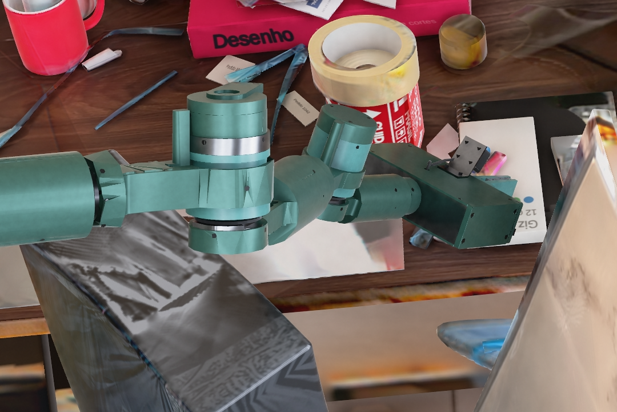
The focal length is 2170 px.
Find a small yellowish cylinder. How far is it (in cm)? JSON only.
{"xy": [462, 49], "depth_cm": 241.4}
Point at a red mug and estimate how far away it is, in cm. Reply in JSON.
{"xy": [37, 35], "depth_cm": 247.8}
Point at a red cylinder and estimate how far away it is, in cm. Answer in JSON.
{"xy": [415, 91], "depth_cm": 230.1}
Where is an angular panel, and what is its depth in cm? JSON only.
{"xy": [575, 338], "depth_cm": 201.0}
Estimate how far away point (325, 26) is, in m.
2.284
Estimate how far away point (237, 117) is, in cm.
166.2
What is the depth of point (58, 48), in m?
2.495
